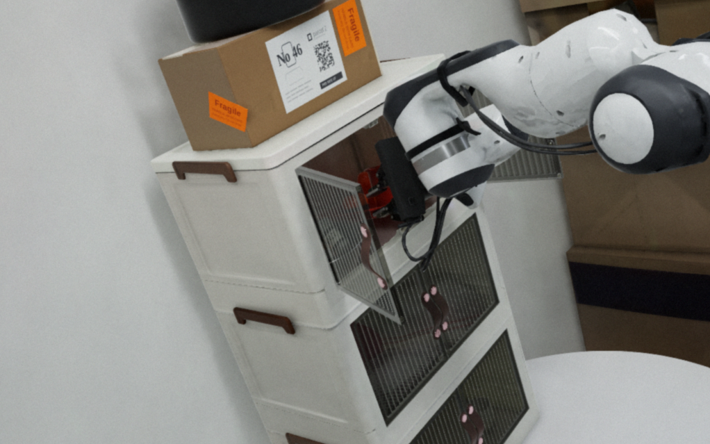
Q1. Tell which is farther away: the cardboard box @ (219,108) or the spot at pixel (640,78).
A1. cardboard box @ (219,108)

Q2. Would the spot at pixel (225,28) be farther from the viewpoint than the spot at pixel (175,371)? Write 1 for yes and 0 for no.
A2. 0

Q3. please estimate depth for the spot at pixel (390,265)
[cm]
A3. 124.3

Q4. The spot at pixel (6,344) — depth? [cm]
A4. 116.1

Q5. How far do you reckon the cardboard box @ (219,108) is from the spot at pixel (225,28)? [cm]
A5. 11.8

Q6. Estimate the distance that separates the spot at pixel (6,344) and the spot at pixel (271,132). [cm]
A6. 51.3

